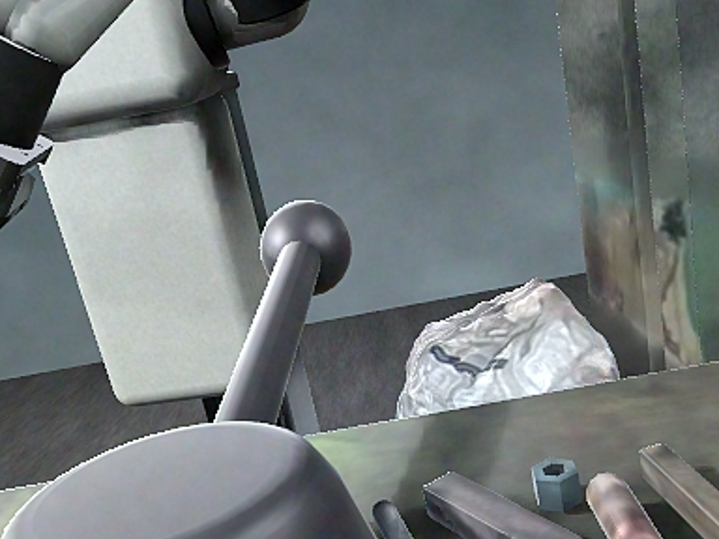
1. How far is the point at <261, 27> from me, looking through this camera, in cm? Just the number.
78
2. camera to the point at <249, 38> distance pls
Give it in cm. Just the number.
79
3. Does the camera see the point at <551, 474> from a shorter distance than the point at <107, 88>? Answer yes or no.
Yes
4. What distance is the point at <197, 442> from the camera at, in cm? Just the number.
17
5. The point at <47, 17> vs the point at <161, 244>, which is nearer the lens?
point at <47, 17>
